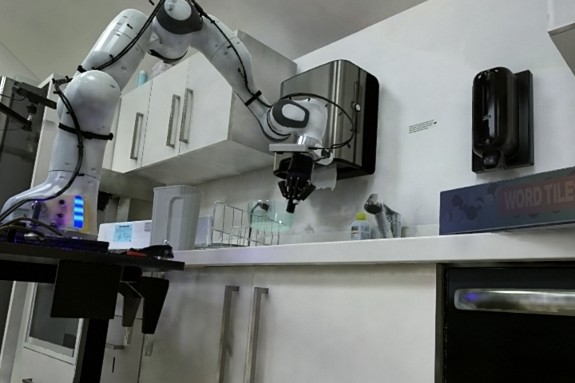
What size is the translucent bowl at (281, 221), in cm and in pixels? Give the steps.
Actual size ≈ 14.0 cm
Edges: (247, 216), (294, 216)
Apparent size = 294 - 247 = 47 px
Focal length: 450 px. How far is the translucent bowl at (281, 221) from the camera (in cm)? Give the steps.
Depth = focal length × actual size / apparent size = 450 × 14.0 / 47 = 134.0 cm
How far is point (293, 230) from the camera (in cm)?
183.2
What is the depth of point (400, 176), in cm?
152.8
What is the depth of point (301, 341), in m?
0.877
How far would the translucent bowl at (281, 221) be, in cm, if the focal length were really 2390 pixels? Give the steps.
Depth = focal length × actual size / apparent size = 2390 × 14.0 / 47 = 711.9 cm
